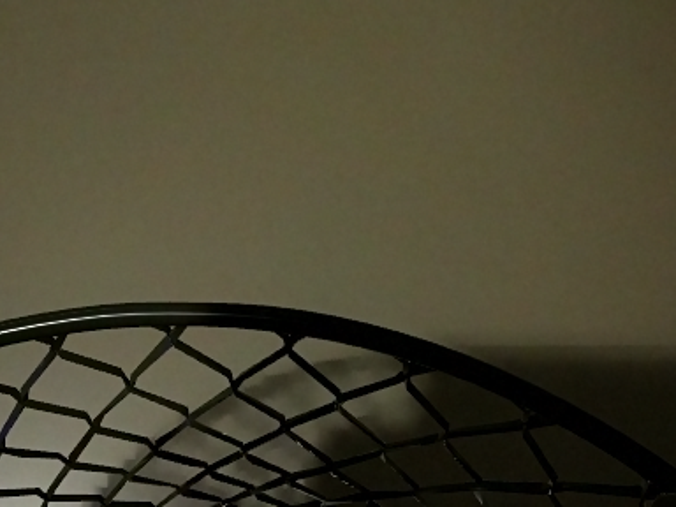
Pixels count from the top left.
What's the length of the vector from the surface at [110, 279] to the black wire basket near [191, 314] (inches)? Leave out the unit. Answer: 4.6
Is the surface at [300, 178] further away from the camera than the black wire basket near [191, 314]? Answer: yes
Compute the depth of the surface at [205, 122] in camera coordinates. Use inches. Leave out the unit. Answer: 8.4
